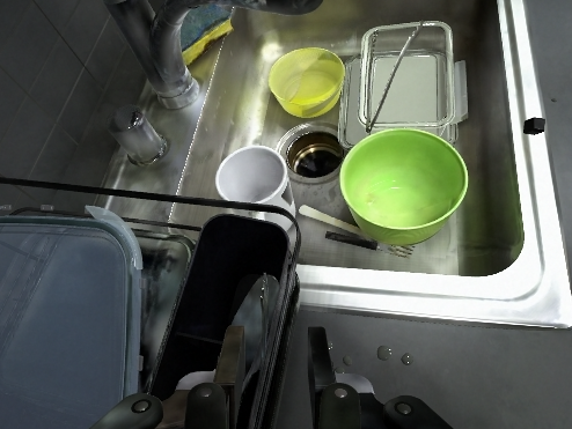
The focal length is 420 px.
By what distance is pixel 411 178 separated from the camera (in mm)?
573

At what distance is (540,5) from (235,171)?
0.43m

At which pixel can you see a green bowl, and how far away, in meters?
(407,205), 0.562 meters

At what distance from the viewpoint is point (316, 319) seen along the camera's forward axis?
388mm

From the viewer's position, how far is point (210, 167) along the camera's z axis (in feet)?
1.89

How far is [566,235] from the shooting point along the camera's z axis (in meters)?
0.38

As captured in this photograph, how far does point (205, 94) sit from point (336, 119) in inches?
8.52

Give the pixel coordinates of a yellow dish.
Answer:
[298,82]

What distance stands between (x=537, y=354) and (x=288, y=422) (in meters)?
0.21

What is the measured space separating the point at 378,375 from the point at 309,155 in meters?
0.41

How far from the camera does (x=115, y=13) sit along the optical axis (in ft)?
1.45

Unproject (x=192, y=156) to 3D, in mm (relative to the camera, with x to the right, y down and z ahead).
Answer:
(-115, -72, 523)

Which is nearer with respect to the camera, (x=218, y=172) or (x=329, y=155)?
(x=218, y=172)

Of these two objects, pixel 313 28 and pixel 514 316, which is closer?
pixel 514 316

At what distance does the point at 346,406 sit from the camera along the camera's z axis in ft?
0.41

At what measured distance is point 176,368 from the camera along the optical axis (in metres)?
0.25

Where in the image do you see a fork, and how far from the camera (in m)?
[331,220], 0.572 m

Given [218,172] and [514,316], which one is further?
[218,172]

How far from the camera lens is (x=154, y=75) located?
510 millimetres

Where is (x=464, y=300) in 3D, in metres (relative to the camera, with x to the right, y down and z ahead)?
(0.155, 0.074, 0.369)

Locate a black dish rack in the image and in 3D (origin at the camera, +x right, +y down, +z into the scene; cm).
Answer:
(114, 191), at (-13.7, -1.8, 33.6)
